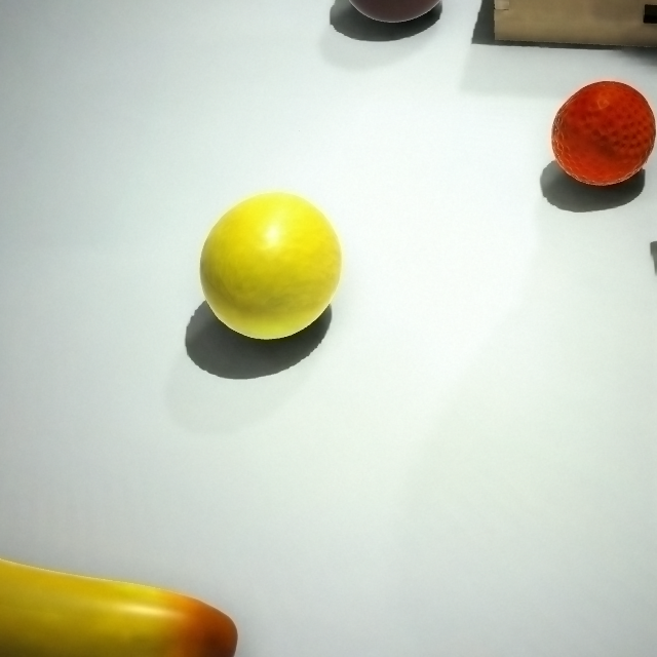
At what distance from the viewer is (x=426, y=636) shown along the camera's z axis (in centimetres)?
60.1

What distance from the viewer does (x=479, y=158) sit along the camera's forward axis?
802mm

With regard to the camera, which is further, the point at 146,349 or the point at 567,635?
the point at 146,349

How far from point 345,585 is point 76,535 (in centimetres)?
10.0

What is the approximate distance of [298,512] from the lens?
25.51 inches

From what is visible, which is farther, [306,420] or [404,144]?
[404,144]

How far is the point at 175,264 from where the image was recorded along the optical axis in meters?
0.761

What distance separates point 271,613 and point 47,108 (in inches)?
13.18

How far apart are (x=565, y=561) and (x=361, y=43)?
34.4cm

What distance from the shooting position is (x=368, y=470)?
661 mm

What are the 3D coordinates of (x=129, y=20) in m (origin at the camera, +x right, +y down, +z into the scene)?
(-0.099, -0.154, 0.914)

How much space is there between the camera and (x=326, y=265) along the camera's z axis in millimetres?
697

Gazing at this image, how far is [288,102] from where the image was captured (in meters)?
0.847

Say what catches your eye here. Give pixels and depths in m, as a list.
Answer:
- yellow lemon (292, 250): 0.686 m
- red strawberry (615, 112): 0.746 m

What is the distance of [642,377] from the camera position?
688 mm

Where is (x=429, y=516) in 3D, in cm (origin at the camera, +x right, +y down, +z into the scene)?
(3.5, 6.6, 64.2)

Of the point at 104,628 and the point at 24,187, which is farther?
the point at 24,187

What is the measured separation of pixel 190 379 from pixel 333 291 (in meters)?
0.065
